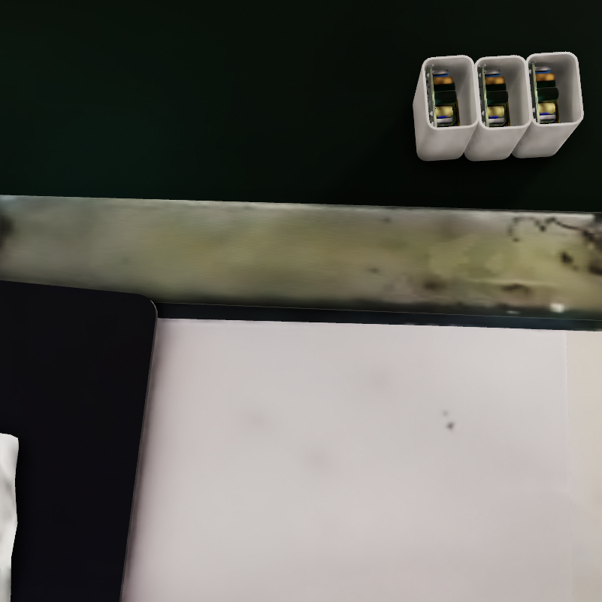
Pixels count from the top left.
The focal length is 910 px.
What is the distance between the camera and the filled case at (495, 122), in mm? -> Around 435 mm.
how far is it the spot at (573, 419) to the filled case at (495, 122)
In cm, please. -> Around 14.5 cm.
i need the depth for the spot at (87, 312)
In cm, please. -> Around 44.4 cm.
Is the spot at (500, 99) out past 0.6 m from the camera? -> No.
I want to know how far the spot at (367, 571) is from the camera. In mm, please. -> Around 426 mm.
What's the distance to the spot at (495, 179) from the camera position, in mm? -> Around 476 mm.
